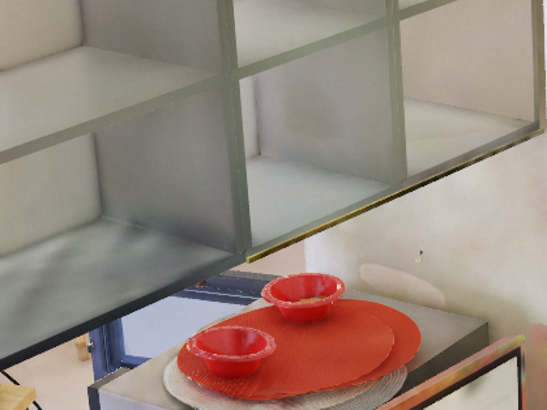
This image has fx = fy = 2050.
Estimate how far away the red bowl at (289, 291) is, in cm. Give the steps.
True span ≈ 13.6 cm
Edge pixels: (262, 297), (339, 297)
Apparent span = 339 - 262 = 77 px
Distance from the camera = focal length * true span / apparent span = 2050 * 13.6 / 77 = 362.1 cm
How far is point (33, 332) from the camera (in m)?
2.698
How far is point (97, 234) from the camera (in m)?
3.037
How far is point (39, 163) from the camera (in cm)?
299.2
